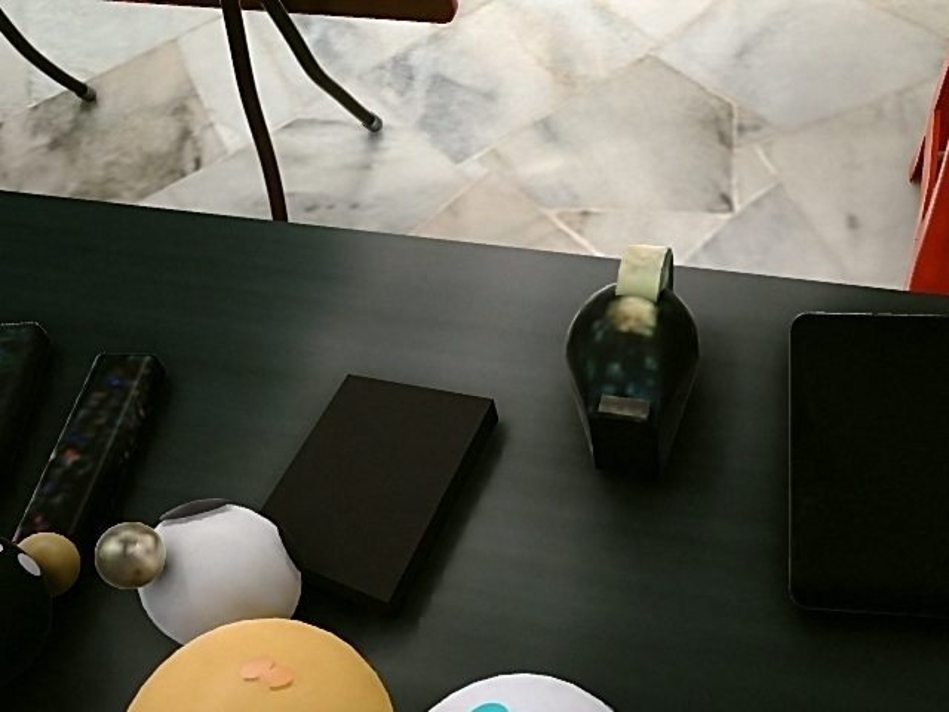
Operator: How long would the dark tape dispenser be if I held it up to a ruler? Roughly is fine.
Robot: 12 centimeters
Operator: From where this photo was taken, how far away is the dark tape dispenser? Roughly is fine.
Robot: 58 centimeters
Operator: Check whether the width of the dark tape dispenser is under 10 centimeters.
Robot: Yes
